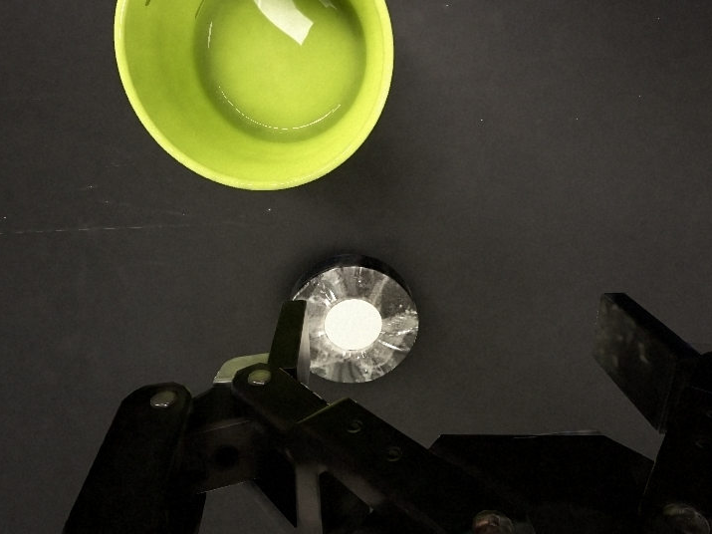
point (161, 356) relative offset (hand frame) = Left by 14 centimeters, down by 9 centimeters and forward by 12 centimeters
point (564, 51) fingertip range = 16 centimeters
point (76, 0) left-right relation to gripper = Left
forward distance from the jaw tips along the tool axis to point (76, 0) = 12 centimeters
